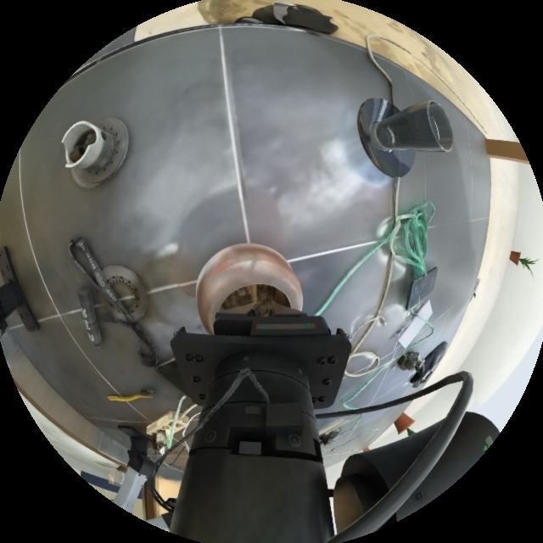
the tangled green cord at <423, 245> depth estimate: 35.2cm
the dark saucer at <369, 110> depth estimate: 20.9cm
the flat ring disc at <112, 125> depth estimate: 14.0cm
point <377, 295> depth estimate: 37.9cm
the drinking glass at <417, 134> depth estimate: 15.1cm
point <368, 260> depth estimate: 33.4cm
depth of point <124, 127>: 14.9cm
